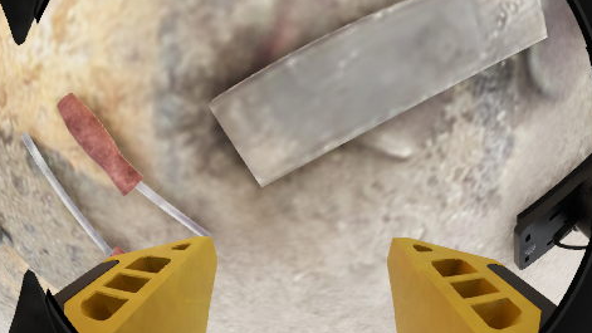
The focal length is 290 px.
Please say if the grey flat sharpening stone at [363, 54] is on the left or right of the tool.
Right
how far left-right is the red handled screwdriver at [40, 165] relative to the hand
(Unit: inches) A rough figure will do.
7 in to the left
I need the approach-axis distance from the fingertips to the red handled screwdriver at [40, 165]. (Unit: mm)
Roughly 42 mm
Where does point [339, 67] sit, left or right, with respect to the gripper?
Right
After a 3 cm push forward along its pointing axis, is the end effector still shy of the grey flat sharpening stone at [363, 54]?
Yes
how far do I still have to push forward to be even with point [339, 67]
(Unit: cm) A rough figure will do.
Roughly 6 cm
